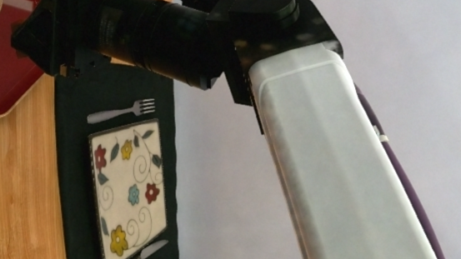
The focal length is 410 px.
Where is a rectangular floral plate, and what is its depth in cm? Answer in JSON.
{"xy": [130, 149], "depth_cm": 67.4}
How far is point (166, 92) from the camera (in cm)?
81.4
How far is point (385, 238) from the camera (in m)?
0.153
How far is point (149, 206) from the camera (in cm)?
73.6
